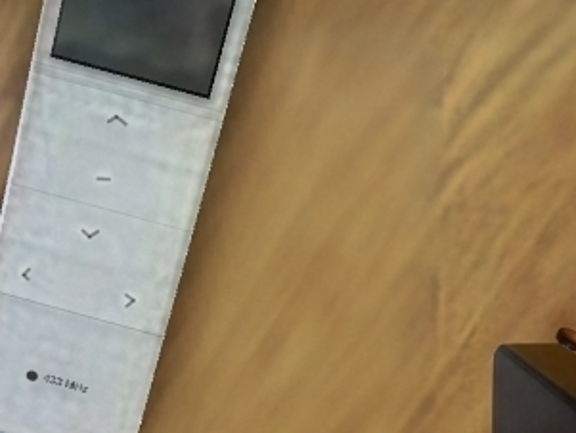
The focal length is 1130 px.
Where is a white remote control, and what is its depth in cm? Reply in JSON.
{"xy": [73, 198], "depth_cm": 25.1}
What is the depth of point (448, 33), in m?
0.24
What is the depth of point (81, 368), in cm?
26.6
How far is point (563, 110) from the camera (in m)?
0.25
